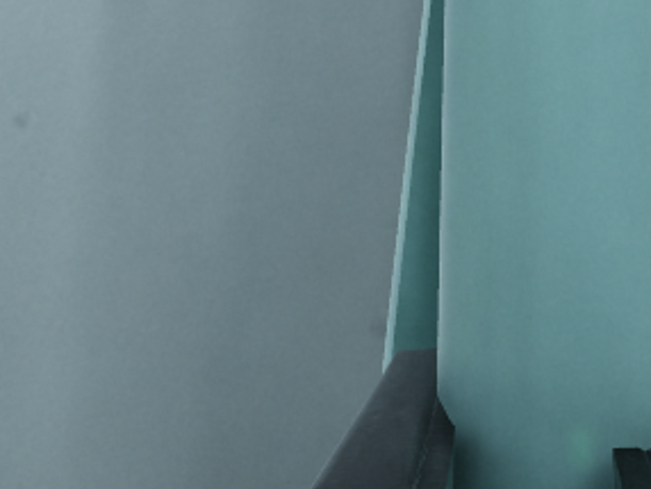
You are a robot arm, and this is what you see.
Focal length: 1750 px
(1) Estimate depth: the surface at <567, 110>. [millimeters]
Solution: 121
(2) Along the viewing direction, how far away is the surface at <524, 21>? [millimeters]
Solution: 124
(3) What's the z-distance of the surface at <451, 328> from the camera? [millimeters]
Solution: 127
